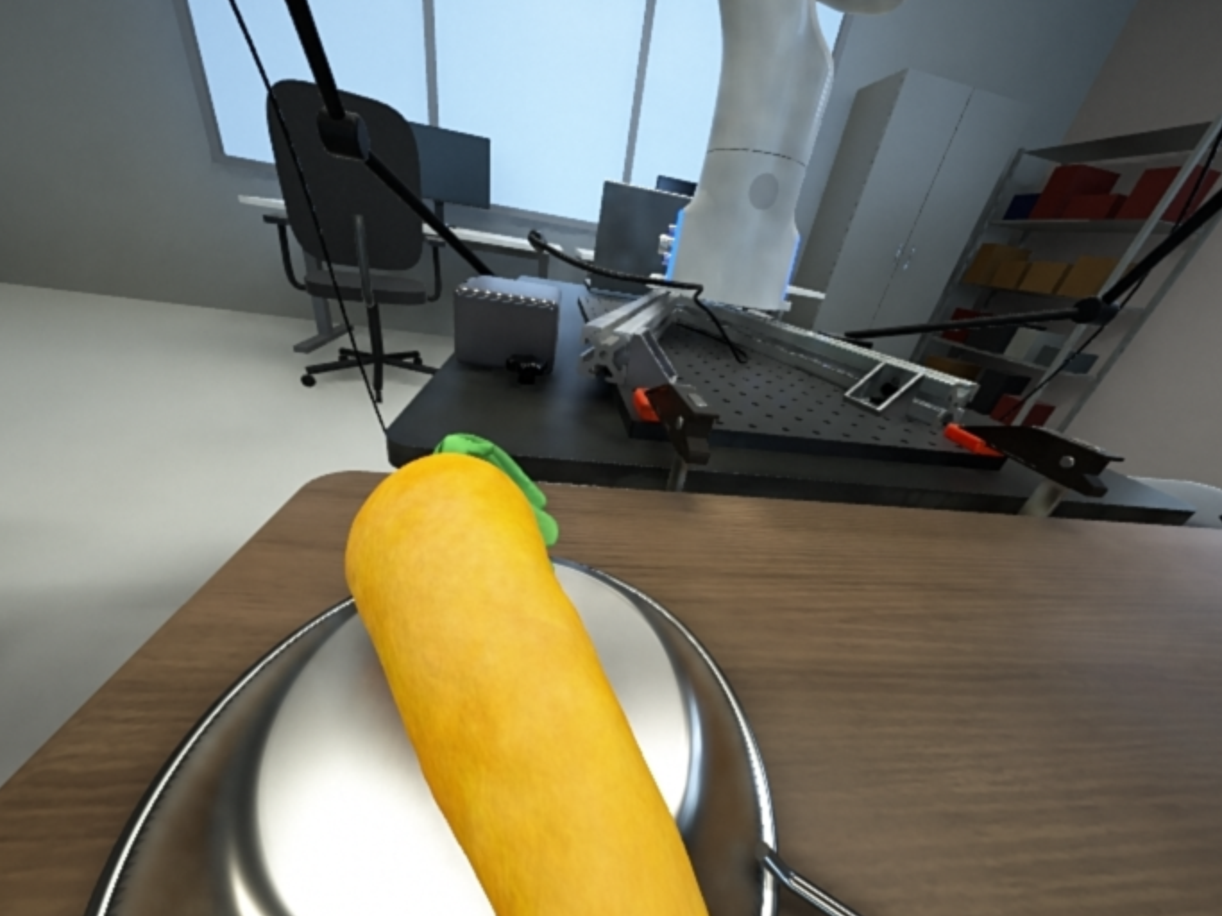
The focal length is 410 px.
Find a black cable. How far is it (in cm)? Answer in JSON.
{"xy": [621, 276], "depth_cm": 23.6}
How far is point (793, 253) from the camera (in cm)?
48.7
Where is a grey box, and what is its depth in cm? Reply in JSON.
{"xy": [483, 330], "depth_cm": 33.3}
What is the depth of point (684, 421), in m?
0.210
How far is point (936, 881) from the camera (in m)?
0.094
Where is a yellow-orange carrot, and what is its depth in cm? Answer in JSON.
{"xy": [439, 637], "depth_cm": 6.7}
